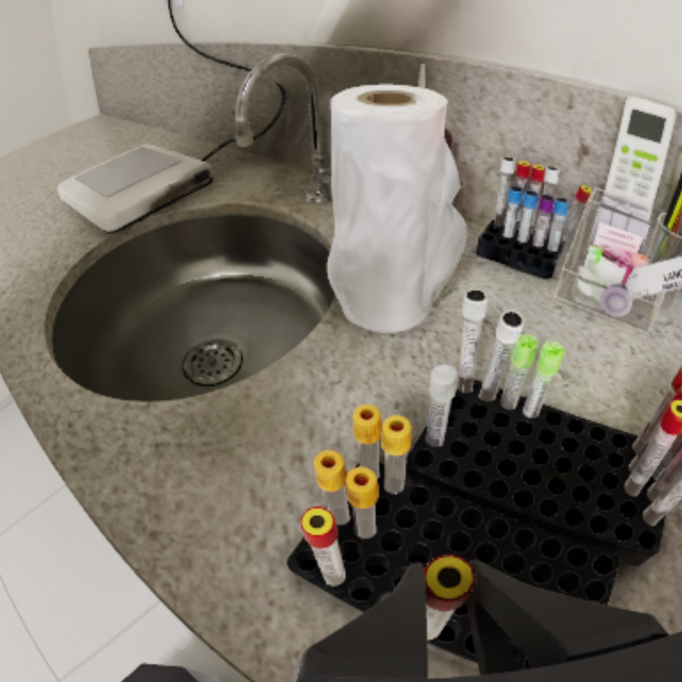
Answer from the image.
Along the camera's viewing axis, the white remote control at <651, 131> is 0.339 metres out.
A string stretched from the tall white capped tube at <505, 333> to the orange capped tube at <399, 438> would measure 0.096 metres.
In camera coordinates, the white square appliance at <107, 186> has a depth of 0.620 metres.
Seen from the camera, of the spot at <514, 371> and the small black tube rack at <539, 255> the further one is the small black tube rack at <539, 255>.
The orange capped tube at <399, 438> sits 0.237 metres from the camera.
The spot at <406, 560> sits 0.253 metres from the camera.
